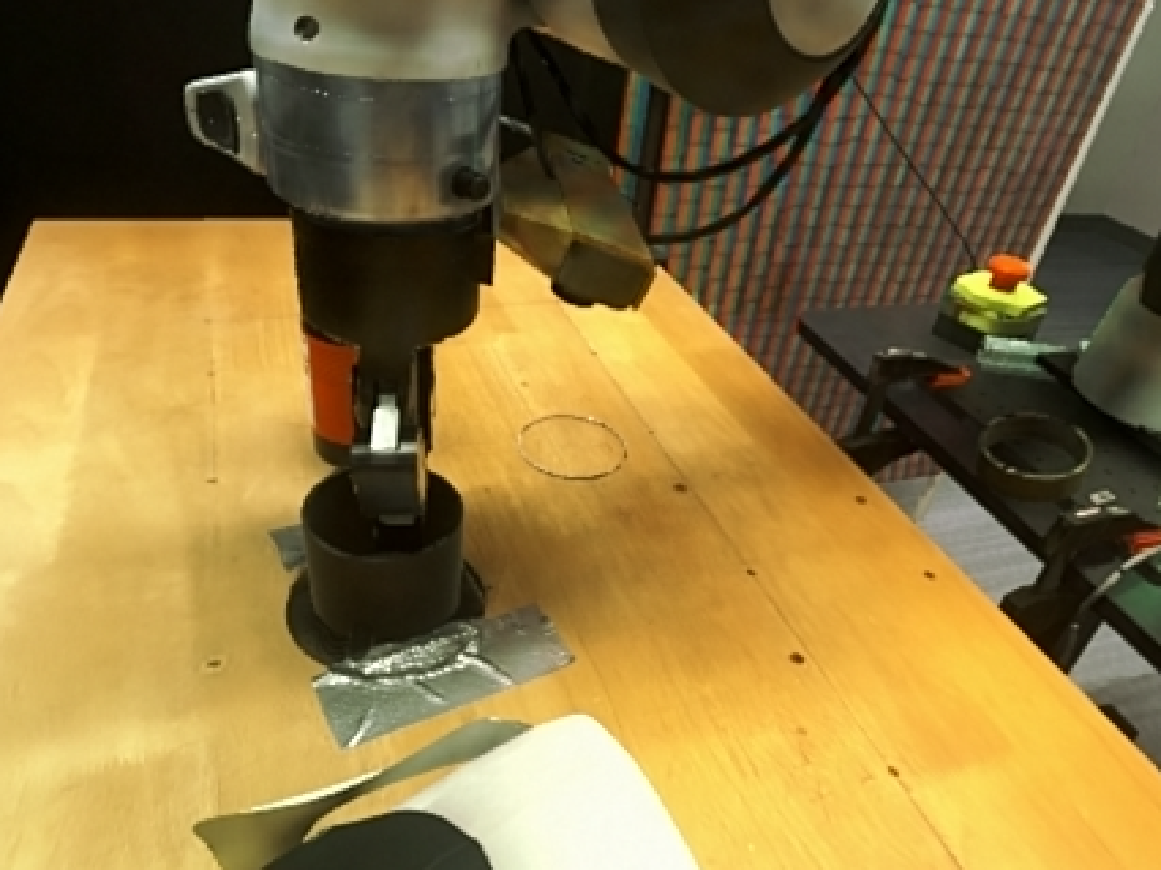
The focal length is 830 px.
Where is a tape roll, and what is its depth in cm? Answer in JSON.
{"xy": [1034, 489], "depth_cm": 63.6}
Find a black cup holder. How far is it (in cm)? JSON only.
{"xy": [399, 634], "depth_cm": 42.0}
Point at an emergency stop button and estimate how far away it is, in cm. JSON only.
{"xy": [971, 309], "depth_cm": 84.9}
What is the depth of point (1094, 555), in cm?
60.8
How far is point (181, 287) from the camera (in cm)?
72.3
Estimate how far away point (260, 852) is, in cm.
31.7
